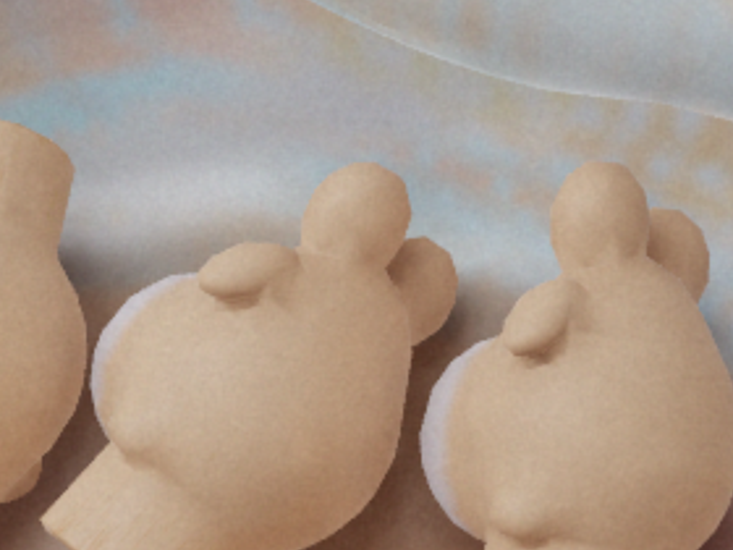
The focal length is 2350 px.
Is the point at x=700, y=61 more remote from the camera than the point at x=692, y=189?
no
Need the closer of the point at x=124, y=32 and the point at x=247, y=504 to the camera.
point at x=247, y=504
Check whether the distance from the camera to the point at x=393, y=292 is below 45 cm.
yes
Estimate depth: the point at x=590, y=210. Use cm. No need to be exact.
21
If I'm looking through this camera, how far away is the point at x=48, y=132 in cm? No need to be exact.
25
